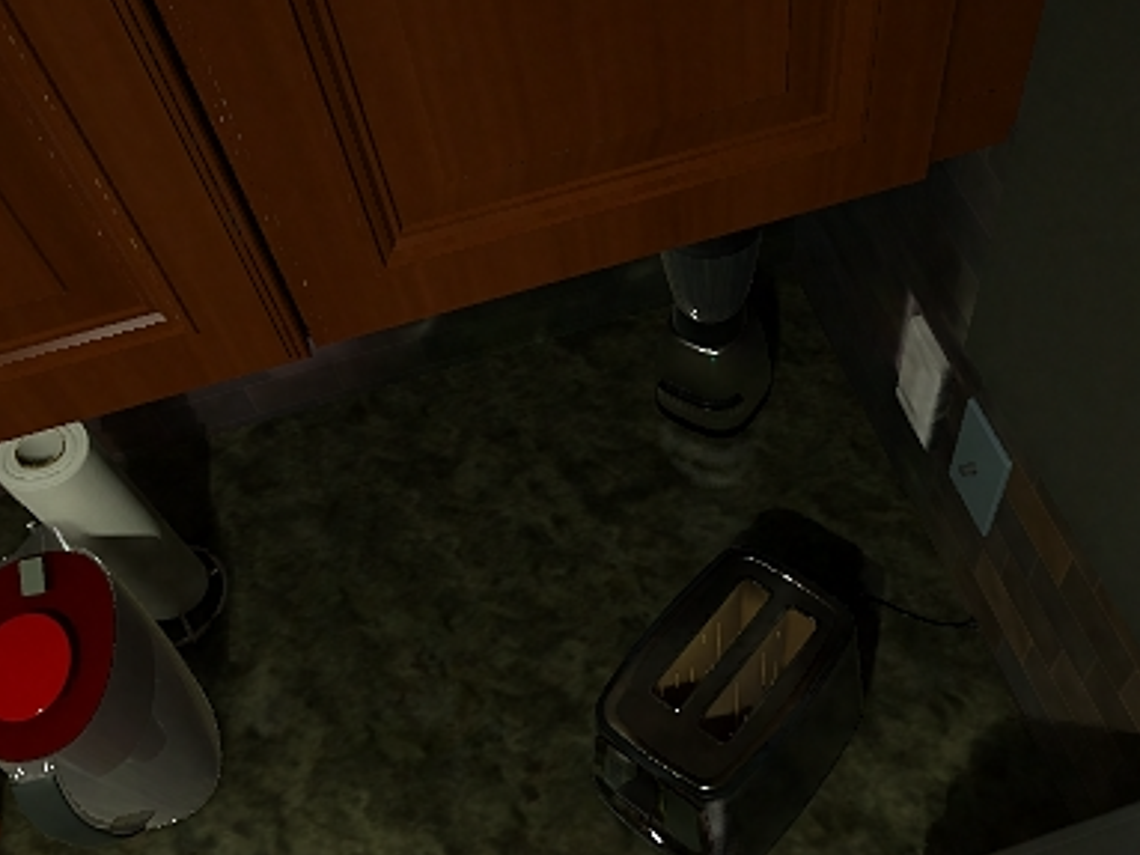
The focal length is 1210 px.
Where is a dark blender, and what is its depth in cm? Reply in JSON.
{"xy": [727, 397], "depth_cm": 129.8}
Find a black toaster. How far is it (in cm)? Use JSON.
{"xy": [703, 755], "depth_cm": 97.6}
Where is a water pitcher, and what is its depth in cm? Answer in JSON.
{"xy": [90, 734], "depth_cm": 96.3}
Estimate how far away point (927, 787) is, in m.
1.137
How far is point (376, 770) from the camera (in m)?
1.182
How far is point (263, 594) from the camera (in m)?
1.291
